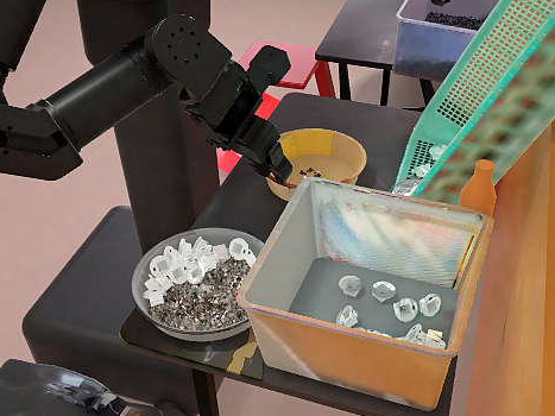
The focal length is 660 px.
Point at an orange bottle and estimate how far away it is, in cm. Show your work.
Pixel: (475, 191)
Edges: (474, 209), (487, 160)
Apparent span = √((487 - 474)² + (209 - 160)²) = 51 px
Physical span ≈ 7.3 cm
Depth = focal length · physical span / apparent span = 660 · 7.3 / 51 = 94.5 cm
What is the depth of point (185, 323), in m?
1.000
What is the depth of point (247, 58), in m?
2.268
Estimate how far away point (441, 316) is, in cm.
100.6
